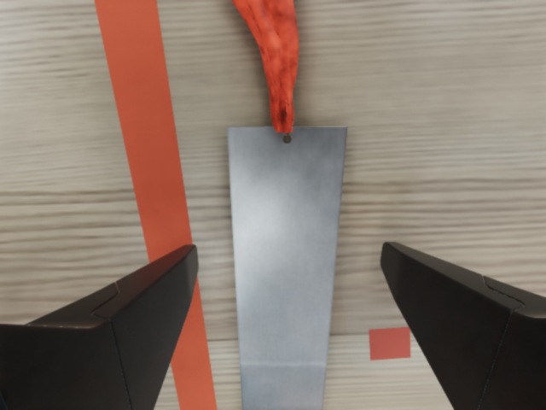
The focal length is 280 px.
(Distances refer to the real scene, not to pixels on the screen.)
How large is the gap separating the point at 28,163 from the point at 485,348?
0.515 ft

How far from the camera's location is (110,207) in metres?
0.116

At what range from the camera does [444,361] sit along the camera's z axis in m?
0.077

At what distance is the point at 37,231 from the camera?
0.119m

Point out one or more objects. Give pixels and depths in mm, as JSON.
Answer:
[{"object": "silver metal plate", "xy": [281, 290], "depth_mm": 127}]

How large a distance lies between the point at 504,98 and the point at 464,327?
86 mm

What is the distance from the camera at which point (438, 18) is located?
9.6 centimetres

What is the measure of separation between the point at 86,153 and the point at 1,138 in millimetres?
31

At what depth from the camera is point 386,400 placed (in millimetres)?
155

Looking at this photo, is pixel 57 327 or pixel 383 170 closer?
pixel 57 327

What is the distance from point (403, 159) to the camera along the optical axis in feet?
0.365

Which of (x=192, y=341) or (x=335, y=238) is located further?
(x=192, y=341)

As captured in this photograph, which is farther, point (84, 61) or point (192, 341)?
point (192, 341)

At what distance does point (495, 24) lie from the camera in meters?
0.096

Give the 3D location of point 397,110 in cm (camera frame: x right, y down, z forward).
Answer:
(4.6, -3.5, 10.5)

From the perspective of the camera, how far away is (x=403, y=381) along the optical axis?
0.494 ft

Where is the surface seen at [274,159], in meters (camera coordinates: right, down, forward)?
(0.000, -0.017, 0.107)

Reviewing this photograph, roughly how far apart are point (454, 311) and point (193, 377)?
131mm
